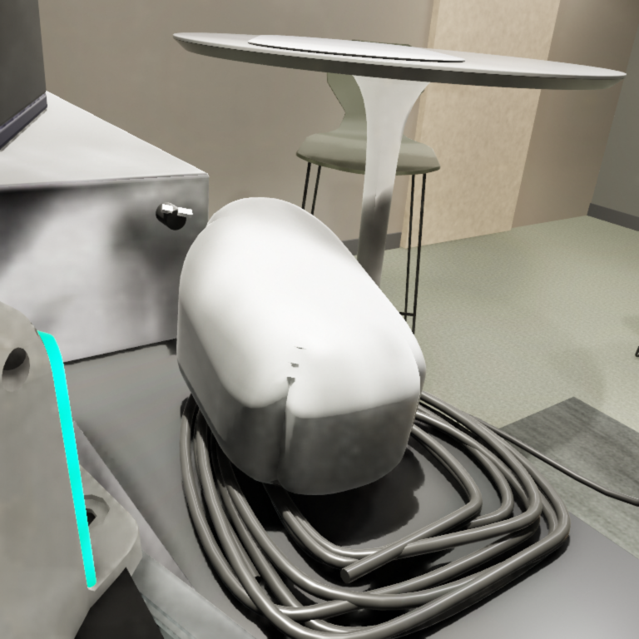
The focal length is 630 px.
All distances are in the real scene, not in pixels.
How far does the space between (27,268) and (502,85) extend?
81.3cm

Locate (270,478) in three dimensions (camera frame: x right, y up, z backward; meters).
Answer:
(-0.023, -0.075, -0.296)

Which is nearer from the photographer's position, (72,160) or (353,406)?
(353,406)

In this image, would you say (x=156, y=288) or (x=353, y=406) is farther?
(x=156, y=288)

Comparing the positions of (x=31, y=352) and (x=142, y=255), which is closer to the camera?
(x=31, y=352)

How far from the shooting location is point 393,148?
1386 millimetres

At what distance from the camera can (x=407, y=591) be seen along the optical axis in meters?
0.26

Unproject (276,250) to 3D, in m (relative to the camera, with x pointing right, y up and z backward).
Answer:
(-0.022, 0.035, -0.321)

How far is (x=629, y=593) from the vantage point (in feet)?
0.93

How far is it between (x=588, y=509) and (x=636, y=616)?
1552 millimetres

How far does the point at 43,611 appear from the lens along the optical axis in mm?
149

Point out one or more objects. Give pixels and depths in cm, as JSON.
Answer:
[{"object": "rounded case", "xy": [294, 367], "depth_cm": 27.3}, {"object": "cable coil", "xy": [529, 491], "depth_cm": 31.6}]

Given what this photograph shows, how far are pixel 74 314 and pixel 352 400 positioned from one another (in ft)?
0.73

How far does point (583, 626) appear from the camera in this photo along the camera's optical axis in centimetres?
26.4

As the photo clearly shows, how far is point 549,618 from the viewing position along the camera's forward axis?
266 millimetres

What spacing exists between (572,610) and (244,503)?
151 mm

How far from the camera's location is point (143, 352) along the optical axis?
1.433 feet

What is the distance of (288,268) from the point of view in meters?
0.31
